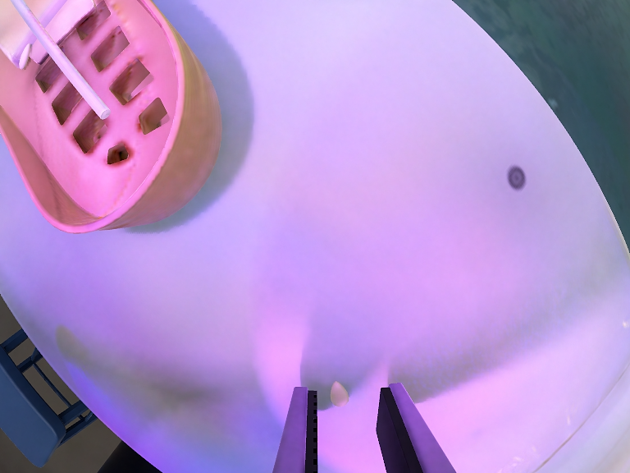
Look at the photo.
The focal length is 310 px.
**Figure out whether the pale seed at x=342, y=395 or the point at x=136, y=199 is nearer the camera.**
point at x=136, y=199

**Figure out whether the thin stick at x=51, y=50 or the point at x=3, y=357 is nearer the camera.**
thin stick at x=51, y=50

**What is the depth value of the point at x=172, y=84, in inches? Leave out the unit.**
3.1

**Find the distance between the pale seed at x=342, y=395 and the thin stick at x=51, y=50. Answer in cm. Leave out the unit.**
16.4

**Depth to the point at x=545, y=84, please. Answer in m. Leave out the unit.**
0.141

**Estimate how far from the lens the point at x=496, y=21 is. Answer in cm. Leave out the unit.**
13.8

